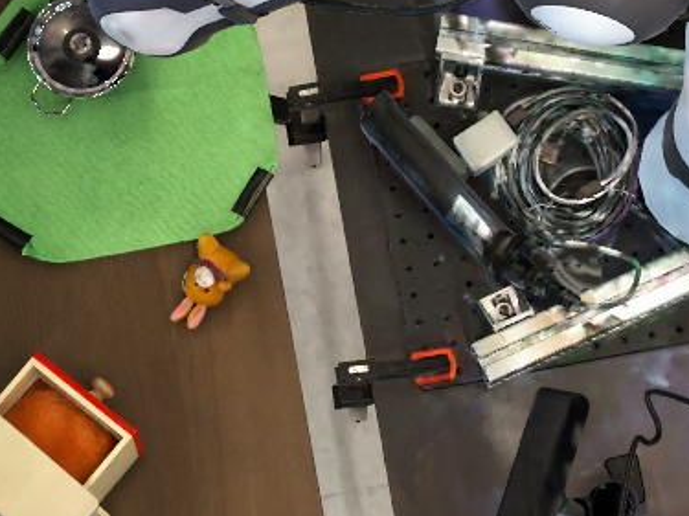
the white power adapter at (x=474, y=147) depth ... 224 cm
the long black bar at (x=412, y=157) z distance from camera ... 221 cm
distance camera to the spot at pixel (x=552, y=285) ... 218 cm
the spot at pixel (x=2, y=15) depth value ... 231 cm
the orange plush toy at (x=210, y=265) distance to camera ... 223 cm
viewer distance to the spot at pixel (x=612, y=213) ... 224 cm
the spot at pixel (x=564, y=395) distance from lens ... 193 cm
